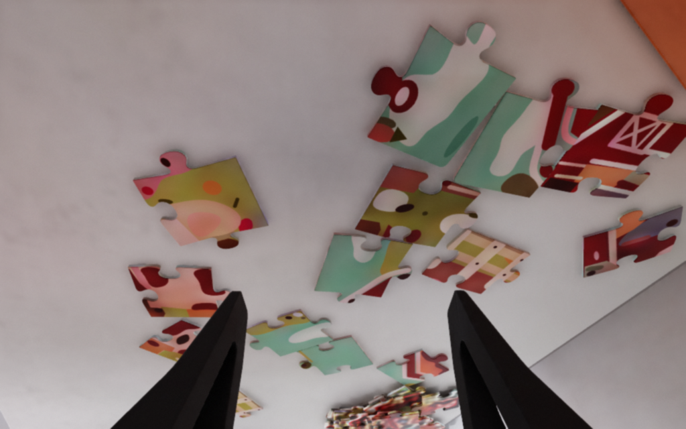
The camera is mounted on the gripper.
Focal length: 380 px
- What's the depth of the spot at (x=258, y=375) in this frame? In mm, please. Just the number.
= 333
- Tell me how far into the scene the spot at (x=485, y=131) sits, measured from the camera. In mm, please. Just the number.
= 174
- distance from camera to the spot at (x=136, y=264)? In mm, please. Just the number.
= 226
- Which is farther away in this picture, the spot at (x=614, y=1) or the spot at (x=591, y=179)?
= spot at (x=591, y=179)
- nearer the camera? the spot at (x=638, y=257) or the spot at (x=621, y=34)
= spot at (x=621, y=34)
